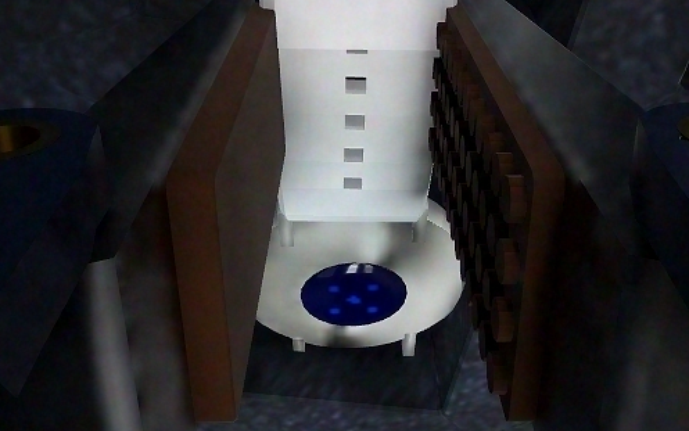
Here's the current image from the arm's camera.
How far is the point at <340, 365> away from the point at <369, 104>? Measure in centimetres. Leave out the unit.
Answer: 7.6
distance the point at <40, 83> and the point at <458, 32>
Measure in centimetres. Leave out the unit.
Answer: 6.1
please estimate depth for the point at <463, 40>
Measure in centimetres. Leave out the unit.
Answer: 7.8
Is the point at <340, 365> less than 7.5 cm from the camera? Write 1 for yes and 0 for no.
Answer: 0
